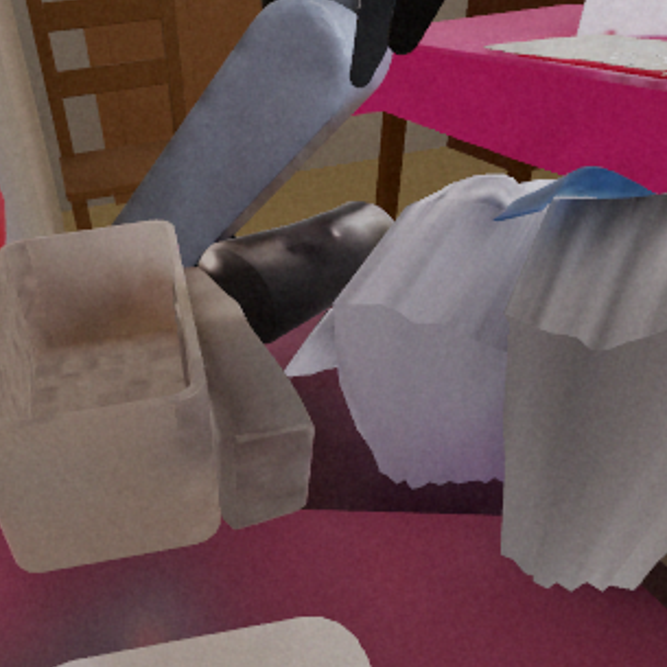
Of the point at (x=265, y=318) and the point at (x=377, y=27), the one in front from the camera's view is the point at (x=377, y=27).
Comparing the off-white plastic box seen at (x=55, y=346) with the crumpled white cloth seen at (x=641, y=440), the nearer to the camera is the crumpled white cloth.
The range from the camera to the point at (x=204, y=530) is 6.7 inches.
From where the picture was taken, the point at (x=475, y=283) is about 5.9 inches away.
